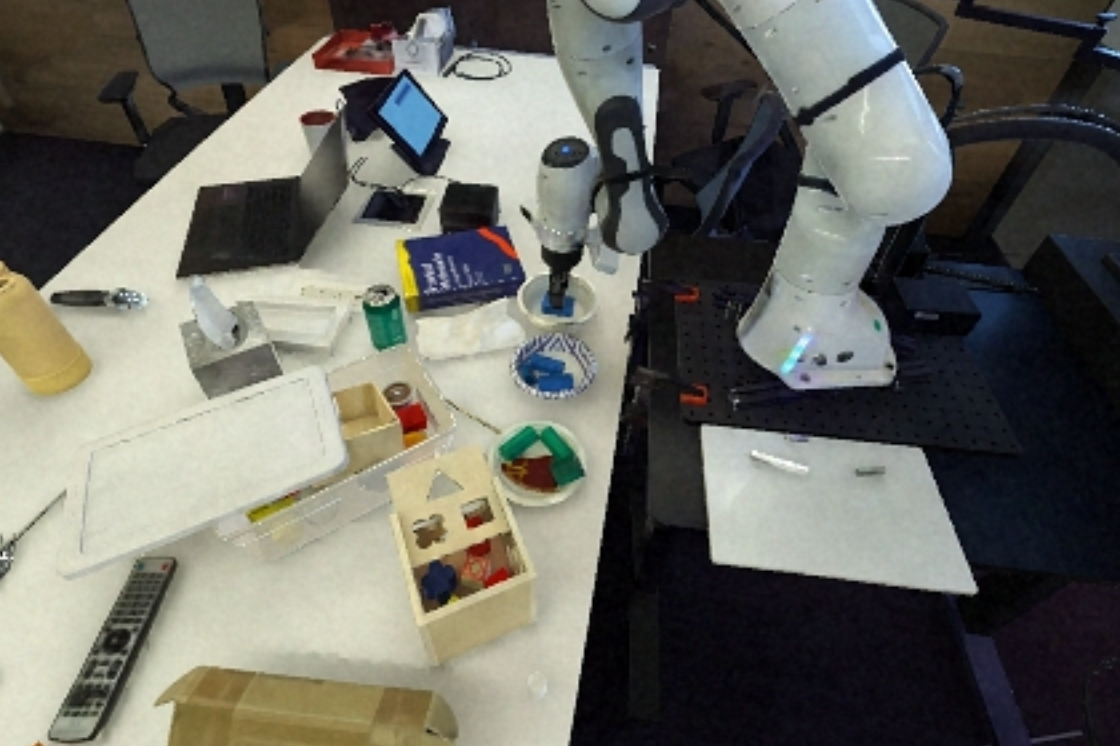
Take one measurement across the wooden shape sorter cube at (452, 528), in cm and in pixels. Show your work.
Actual span ≈ 23.7 cm
Opposite edges: (429, 458), (490, 641)
Span in pixels = √((490 - 429)² + (641 - 458)²) = 193 px
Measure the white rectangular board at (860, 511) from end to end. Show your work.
Actual span ≈ 29.6 cm
Opposite edges: (706, 495), (948, 521)
Span in pixels = √((948 - 706)² + (521 - 495)²) = 243 px
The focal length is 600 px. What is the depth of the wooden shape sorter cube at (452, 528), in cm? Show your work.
Distance = focal length × actual span / span in pixels = 600 × 23.7 / 193 = 73.7 cm
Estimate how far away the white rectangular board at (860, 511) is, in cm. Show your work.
Distance = focal length × actual span / span in pixels = 600 × 29.6 / 243 = 73.1 cm
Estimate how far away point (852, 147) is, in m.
0.584
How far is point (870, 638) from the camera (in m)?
1.480
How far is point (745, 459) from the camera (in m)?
0.783
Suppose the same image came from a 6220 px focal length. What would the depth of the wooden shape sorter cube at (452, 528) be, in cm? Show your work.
Distance = focal length × actual span / span in pixels = 6220 × 23.7 / 193 = 763.8 cm
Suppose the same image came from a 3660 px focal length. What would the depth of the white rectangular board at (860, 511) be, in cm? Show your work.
Distance = focal length × actual span / span in pixels = 3660 × 29.6 / 243 = 445.8 cm
